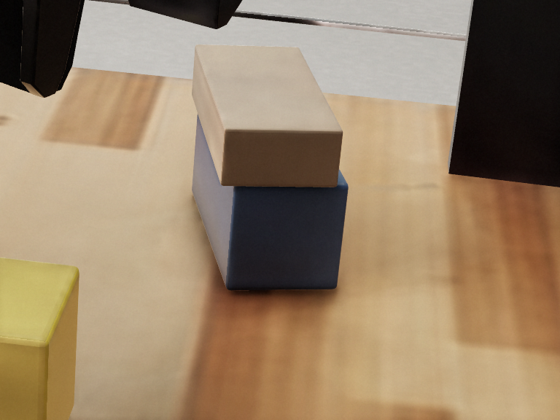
Prompt: What is the distance between the camera and the surface at <32, 356> (centimeters)? Just the number.
Response: 26.3

Prompt: Give the 3D distance separating the surface at <317, 161> and the rectangular block at pixel <247, 112>. Use centimeters. Just the number.
Response: 2.1

Prompt: what is distance of the rectangular block at pixel <247, 112> to the camera
Use centimeters. Just the number.
Response: 39.9

Prompt: What's the camera's distance to the surface at <481, 65> (centimeters)? Just the number.
Response: 47.5

Prompt: Checking: how far is the surface at <317, 161> from my camera right now (centimeters)? Just the number.
Response: 39.6

